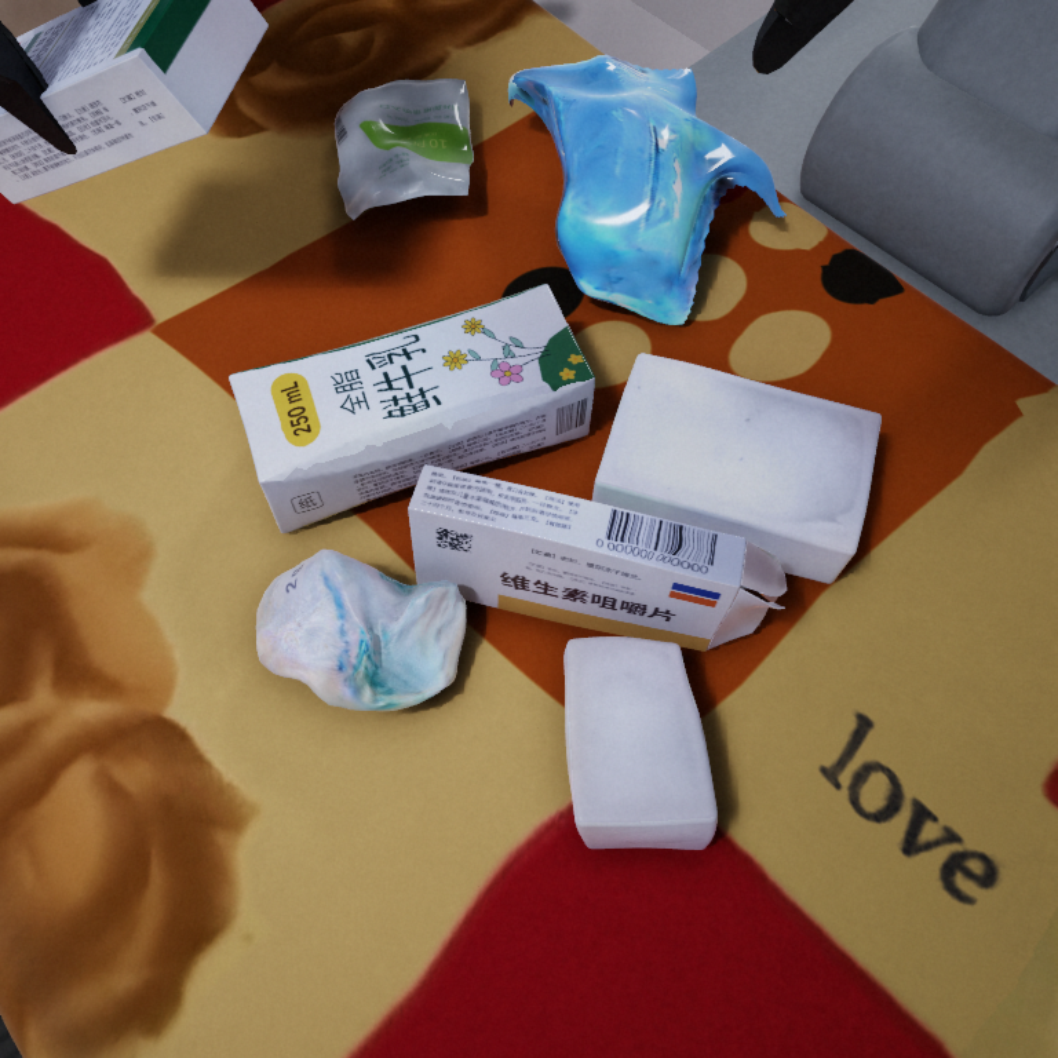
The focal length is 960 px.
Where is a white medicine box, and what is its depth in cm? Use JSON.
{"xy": [513, 526], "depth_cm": 30.3}
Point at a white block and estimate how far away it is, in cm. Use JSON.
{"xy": [617, 695], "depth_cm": 29.6}
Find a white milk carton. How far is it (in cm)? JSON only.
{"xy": [340, 400], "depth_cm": 33.8}
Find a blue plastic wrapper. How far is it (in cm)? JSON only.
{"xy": [635, 212], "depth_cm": 37.8}
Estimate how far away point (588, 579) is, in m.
0.312
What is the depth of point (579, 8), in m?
1.331
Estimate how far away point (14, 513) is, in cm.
36.7
